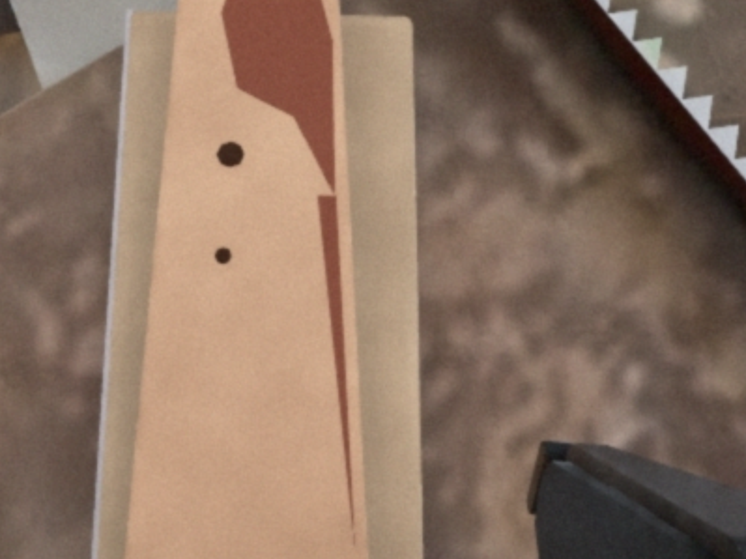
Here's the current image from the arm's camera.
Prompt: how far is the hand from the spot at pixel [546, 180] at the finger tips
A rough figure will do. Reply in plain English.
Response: 7 cm, roughly.

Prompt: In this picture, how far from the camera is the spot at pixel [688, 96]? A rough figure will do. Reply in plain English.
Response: Close to 20 cm.

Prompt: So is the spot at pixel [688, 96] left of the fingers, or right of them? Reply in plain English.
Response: Right for the spot at pixel [688, 96].

